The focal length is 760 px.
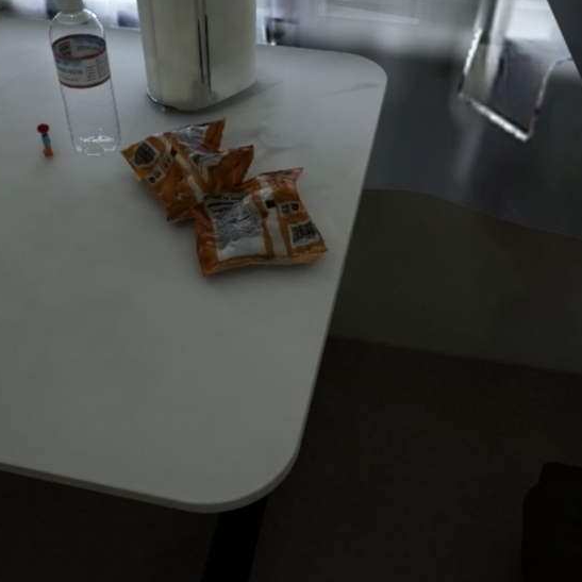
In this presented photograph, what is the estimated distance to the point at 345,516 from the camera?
141.9cm

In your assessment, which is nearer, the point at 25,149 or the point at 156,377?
the point at 156,377

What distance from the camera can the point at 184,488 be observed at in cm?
60.7

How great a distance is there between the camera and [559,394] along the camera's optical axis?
1.644 m

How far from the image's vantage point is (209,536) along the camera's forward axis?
138.0 centimetres

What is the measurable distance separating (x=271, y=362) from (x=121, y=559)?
81.1 centimetres

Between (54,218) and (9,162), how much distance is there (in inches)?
5.52

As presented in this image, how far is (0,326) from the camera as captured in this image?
73.1cm

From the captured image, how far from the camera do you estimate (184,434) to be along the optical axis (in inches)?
25.39

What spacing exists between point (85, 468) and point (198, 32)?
0.575 meters

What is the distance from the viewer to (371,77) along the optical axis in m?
1.108

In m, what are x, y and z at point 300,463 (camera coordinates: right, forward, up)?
(0.018, 1.499, -0.341)

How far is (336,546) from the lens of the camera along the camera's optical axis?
137.5 cm

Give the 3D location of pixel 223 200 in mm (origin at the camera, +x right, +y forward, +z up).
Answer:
(-76, 846, 102)

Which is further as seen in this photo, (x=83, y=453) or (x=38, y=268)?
(x=38, y=268)

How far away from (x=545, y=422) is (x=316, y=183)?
0.928m

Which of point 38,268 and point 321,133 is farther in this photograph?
point 321,133
